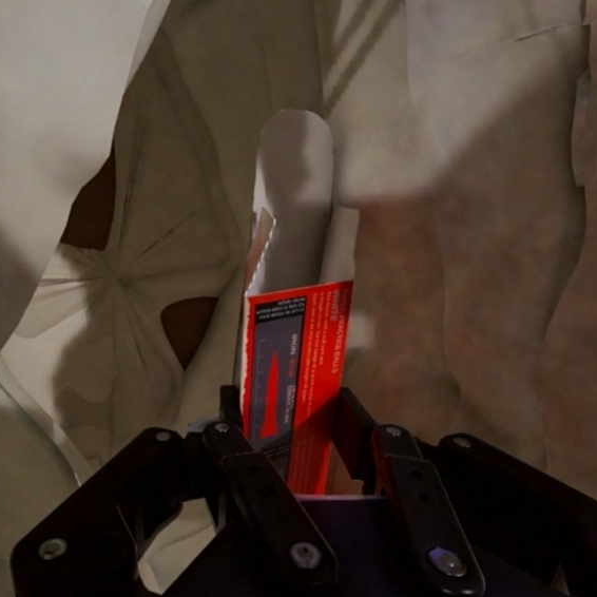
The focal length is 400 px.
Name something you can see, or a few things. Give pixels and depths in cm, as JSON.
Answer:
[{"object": "red box", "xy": [295, 309], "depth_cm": 13.8}]

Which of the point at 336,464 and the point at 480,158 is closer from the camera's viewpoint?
the point at 480,158

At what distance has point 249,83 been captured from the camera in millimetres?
248

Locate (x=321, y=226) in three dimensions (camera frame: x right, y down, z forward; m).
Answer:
(0.004, -0.027, 0.189)

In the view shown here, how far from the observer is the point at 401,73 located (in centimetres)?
16.2

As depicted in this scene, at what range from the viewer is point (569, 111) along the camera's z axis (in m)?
0.135

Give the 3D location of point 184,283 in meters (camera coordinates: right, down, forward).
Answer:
(-0.104, -0.009, 0.332)

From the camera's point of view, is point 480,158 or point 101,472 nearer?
point 101,472

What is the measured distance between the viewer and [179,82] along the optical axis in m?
0.287

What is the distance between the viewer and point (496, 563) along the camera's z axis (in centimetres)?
8.1

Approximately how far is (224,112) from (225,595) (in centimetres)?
27.1

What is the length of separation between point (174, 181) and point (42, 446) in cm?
20.6

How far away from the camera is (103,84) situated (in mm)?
45

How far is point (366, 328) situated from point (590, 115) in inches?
4.91

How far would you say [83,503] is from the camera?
0.072 meters

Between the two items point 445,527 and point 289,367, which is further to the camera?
point 289,367

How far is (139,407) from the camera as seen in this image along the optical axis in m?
0.312

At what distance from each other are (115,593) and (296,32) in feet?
0.762
